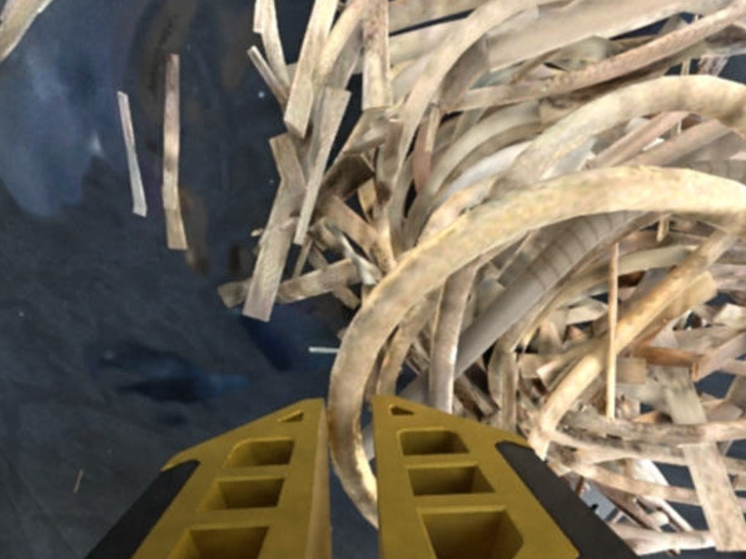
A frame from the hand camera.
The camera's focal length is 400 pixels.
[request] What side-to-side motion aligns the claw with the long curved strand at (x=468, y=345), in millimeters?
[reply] right by 43mm
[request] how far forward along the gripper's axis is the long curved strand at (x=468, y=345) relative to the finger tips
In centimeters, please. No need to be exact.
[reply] around 4cm
